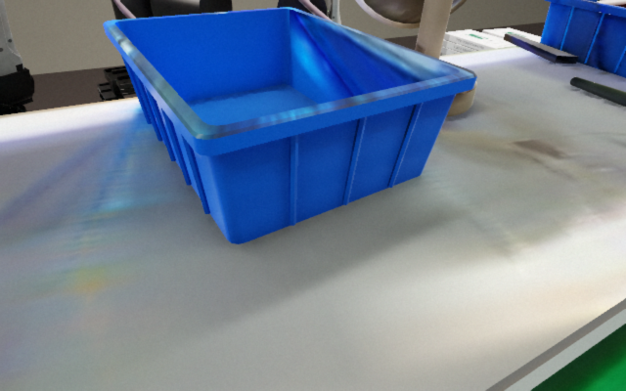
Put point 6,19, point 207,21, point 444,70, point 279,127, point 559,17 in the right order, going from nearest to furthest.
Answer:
point 279,127 → point 444,70 → point 207,21 → point 559,17 → point 6,19

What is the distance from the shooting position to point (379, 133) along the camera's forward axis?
170 mm

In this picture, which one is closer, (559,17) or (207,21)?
(207,21)

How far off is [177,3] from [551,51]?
403 mm

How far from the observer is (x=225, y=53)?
0.283 meters

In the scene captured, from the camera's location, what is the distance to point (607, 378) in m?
0.377

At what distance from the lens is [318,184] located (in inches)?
6.63

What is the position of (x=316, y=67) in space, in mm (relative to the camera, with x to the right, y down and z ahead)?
(3, -97, 281)

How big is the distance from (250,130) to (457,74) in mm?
110

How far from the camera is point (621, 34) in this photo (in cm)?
37.2

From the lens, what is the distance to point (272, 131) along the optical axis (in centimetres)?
12.9

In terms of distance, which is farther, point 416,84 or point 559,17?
point 559,17

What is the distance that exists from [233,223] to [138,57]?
97 millimetres

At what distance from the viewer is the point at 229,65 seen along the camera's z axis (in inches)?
11.36

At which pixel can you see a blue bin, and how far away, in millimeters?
(252, 143), 127 millimeters

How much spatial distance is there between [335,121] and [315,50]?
0.157 metres

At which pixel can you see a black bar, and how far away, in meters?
(520, 40), 0.456 meters

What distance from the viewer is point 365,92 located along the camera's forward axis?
242 mm

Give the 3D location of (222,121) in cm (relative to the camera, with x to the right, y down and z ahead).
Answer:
(-6.3, -5.1, 25.7)
